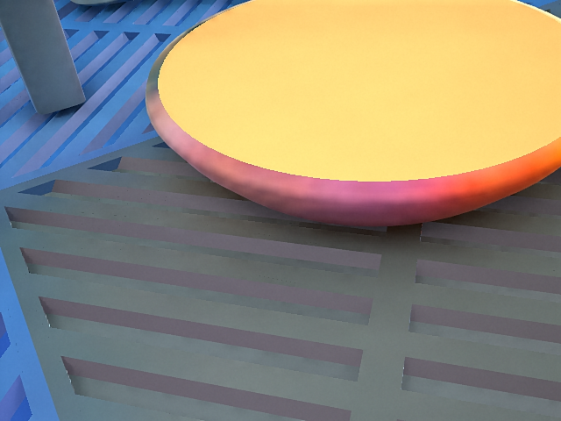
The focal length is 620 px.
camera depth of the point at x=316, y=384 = 0.143 metres
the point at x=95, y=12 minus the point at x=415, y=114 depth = 0.166 metres
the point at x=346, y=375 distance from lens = 0.149 metres
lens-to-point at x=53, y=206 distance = 0.202 metres
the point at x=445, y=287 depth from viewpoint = 0.164 metres
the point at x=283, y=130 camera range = 0.178 metres
